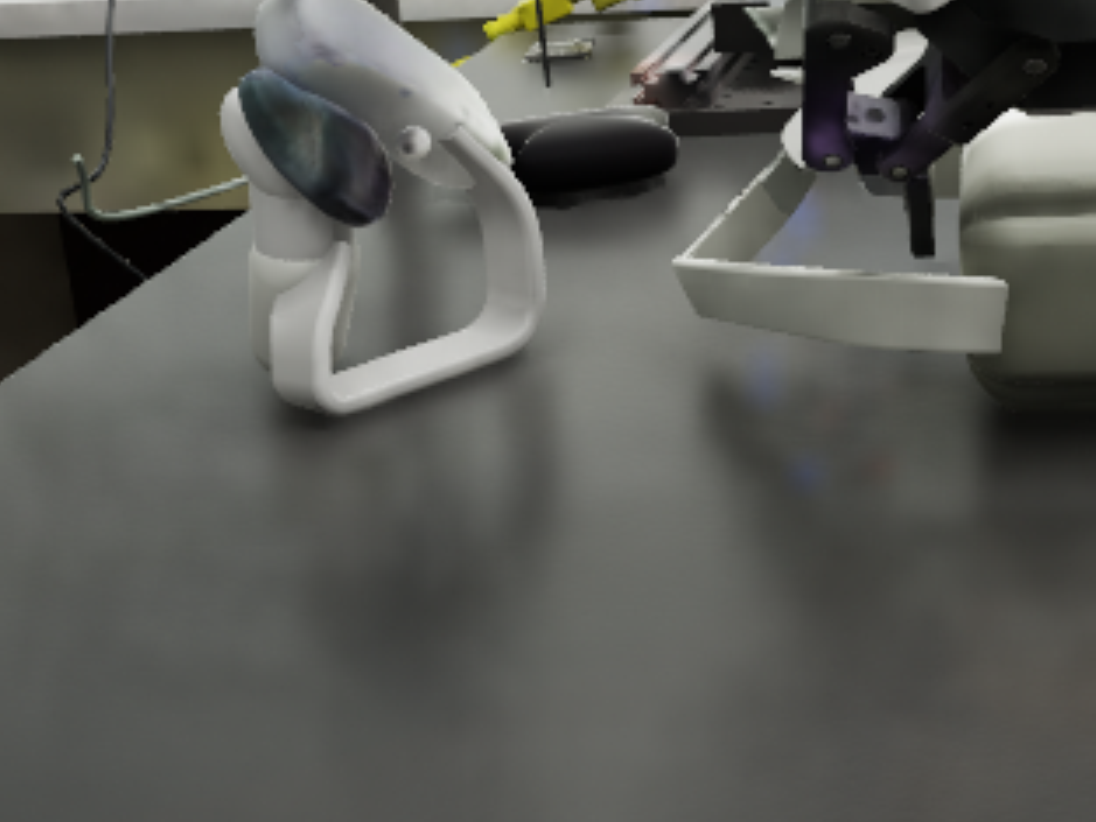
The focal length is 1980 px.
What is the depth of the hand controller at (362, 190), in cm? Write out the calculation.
Physical size ~ 8.3 cm
Edge pixels: (252, 205), (507, 171)
Size in pixels = sqrt((507 - 252)**2 + (205 - 171)**2) = 257 px
Distance from the camera = focal length * physical size / size in pixels = 1980 * 8.3 / 257 = 63.9 cm
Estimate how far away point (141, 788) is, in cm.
41.4
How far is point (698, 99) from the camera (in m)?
1.005
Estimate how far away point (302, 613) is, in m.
0.491
